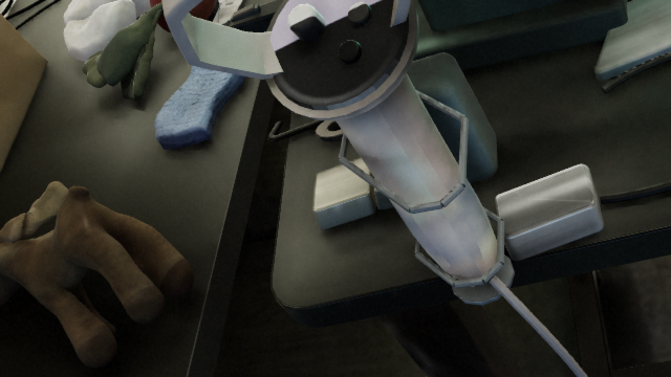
For the plush turnip at (133, 59) and the brown plush animal at (110, 252), whose distance to the camera is larger?
Answer:
plush turnip
How far is the light blue kitchen sponge at (208, 86) from where the picture was taken? Answer in centimetres. Just the number.
Answer:
74.5
Estimate depth: point (532, 336). Answer in centimetres. Just the number.
Answer:
125.6
point (86, 164) vs point (527, 356), which is further away
Answer:
point (527, 356)
Could you estimate how far point (627, 173) is from the camera? Answer in centimetres. Just the number.
Answer:
32.4
